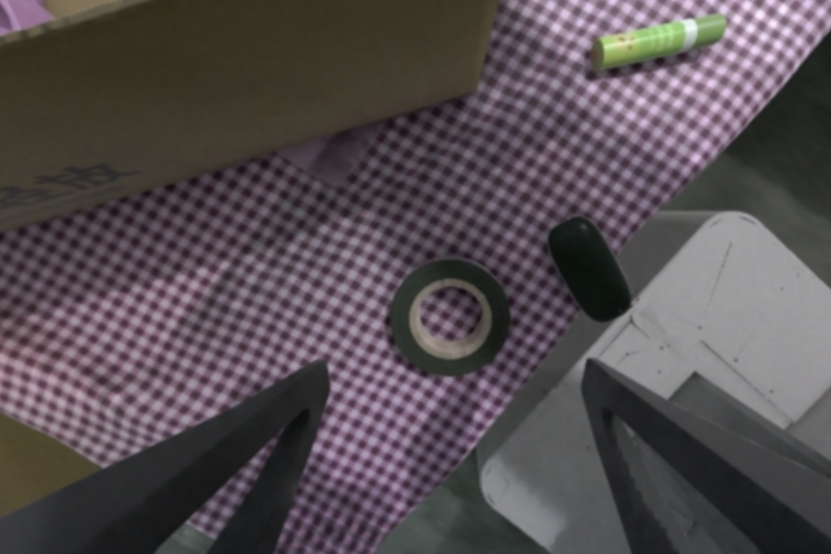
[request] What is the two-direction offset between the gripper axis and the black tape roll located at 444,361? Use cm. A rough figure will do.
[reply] Left: 1 centimetre, then down: 4 centimetres.
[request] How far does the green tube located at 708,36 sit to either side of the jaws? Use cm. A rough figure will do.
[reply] Right: 12 centimetres.
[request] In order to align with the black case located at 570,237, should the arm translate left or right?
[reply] Right.
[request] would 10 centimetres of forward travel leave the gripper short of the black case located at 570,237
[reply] No.
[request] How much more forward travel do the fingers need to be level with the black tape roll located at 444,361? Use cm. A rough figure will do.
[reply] About 5 centimetres.
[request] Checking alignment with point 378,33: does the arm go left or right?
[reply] Left.
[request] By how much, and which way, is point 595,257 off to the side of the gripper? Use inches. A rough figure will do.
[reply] Right: 3 inches.
